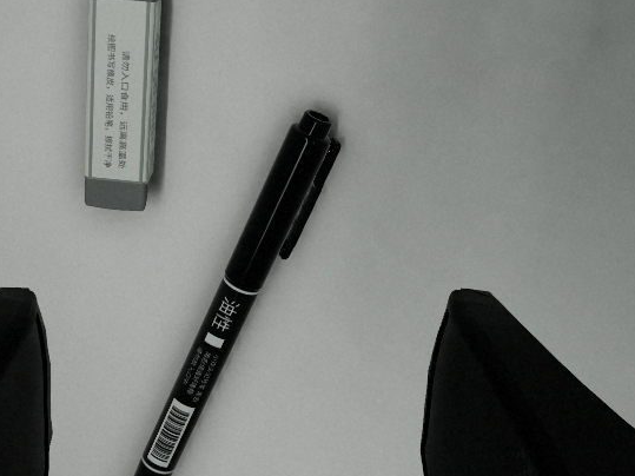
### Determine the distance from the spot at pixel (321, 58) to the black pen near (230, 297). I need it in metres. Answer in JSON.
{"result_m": 0.066}

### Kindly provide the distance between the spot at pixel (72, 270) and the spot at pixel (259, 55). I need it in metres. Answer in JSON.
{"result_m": 0.078}

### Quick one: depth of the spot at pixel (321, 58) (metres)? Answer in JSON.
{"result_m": 0.269}

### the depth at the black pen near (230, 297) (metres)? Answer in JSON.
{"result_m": 0.282}

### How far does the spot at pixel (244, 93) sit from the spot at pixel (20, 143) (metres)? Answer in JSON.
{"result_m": 0.060}

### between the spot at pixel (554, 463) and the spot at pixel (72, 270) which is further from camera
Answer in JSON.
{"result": "spot at pixel (72, 270)"}

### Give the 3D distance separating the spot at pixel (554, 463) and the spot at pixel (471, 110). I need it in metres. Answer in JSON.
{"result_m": 0.196}

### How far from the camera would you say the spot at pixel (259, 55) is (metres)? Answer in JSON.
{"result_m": 0.269}

